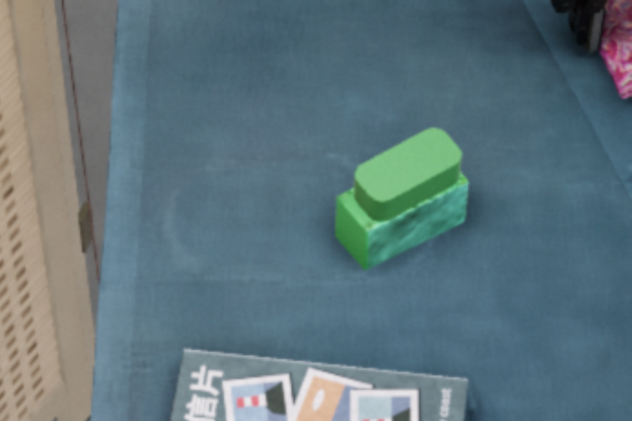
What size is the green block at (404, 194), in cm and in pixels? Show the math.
Real size ≈ 7.7 cm
Edge pixels: (335, 230), (460, 167)
Size in pixels = √((460 - 335)² + (230 - 167)²) = 140 px
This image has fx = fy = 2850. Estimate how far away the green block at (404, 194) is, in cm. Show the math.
Depth = focal length × real size / size in pixels = 2850 × 7.7 / 140 = 156.8 cm
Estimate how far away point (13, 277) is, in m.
2.12
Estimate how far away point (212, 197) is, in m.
1.56
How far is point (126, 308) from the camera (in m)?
1.52
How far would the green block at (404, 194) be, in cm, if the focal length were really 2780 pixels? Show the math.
Depth = focal length × real size / size in pixels = 2780 × 7.7 / 140 = 152.9 cm
